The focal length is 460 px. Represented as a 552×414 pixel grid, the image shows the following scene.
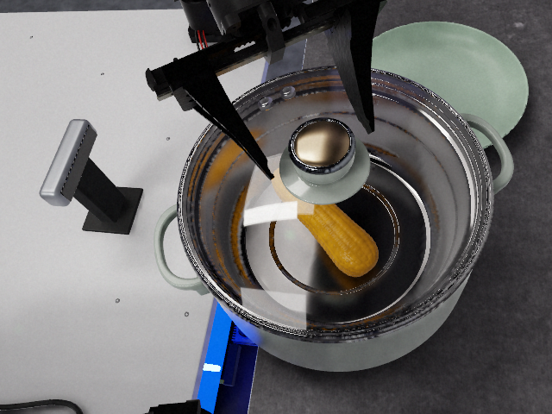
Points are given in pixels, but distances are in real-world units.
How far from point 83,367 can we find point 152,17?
504 millimetres

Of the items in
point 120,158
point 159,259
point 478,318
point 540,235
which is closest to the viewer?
point 159,259

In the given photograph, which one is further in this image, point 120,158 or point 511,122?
point 120,158

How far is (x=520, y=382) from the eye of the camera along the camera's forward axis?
15.54 inches

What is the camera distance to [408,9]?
0.619 m

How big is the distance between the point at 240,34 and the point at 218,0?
29 millimetres

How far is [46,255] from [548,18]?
0.676 metres

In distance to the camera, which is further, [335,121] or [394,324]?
[335,121]

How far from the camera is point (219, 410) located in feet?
3.303

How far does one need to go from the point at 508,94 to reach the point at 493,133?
187 millimetres

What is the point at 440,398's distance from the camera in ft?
1.307

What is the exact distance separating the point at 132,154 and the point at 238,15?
34.0 cm

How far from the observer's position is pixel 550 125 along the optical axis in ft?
1.660

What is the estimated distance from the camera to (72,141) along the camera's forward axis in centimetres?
44.2

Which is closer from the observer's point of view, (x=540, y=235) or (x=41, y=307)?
(x=540, y=235)

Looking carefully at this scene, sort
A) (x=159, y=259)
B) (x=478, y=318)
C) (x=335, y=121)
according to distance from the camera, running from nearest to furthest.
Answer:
(x=335, y=121) → (x=159, y=259) → (x=478, y=318)

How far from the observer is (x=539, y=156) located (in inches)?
19.31

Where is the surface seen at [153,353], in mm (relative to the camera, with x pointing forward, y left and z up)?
(457, 122, -146)

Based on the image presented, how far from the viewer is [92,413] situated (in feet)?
1.441

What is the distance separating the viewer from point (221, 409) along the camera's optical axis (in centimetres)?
100.8

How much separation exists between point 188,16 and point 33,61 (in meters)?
0.260

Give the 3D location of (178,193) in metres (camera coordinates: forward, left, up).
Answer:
(0.364, 0.077, 0.011)

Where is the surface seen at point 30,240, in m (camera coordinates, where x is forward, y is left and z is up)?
(0.542, 0.290, -0.039)
